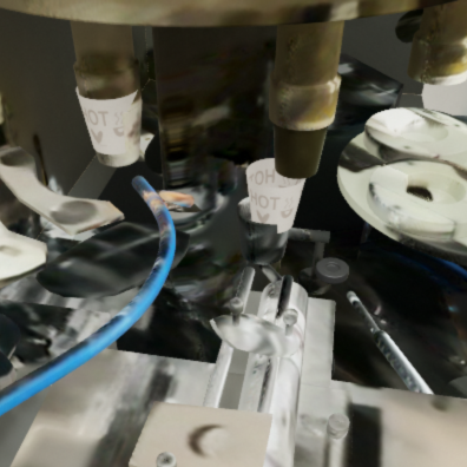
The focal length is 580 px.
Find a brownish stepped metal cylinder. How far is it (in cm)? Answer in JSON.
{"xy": [300, 102], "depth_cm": 38.0}
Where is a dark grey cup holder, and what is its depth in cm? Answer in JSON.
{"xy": [258, 248], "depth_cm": 48.0}
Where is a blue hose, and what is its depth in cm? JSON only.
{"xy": [140, 306], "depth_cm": 30.8}
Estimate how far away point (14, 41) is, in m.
0.68
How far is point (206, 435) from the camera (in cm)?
26.8
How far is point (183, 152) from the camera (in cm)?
56.7
